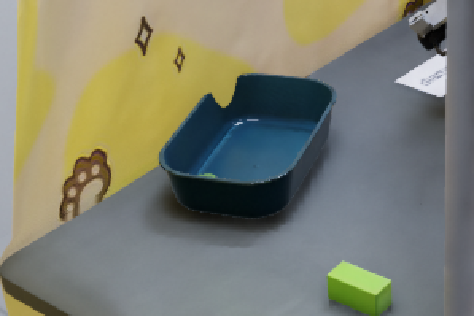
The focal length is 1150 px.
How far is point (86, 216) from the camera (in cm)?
137.5
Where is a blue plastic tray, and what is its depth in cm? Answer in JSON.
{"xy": [250, 134], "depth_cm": 149.8}
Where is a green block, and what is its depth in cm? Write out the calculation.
Location: (350, 283)
Edge pixels: (326, 276), (392, 302)
Size in pixels = √((392 − 326)² + (302 − 276)²) = 71 px
True size ≈ 7.4 cm
Depth = focal length × true size / size in pixels = 1150 × 7.4 / 71 = 119.9 cm
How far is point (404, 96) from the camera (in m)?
1.556
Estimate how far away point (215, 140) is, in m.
1.484
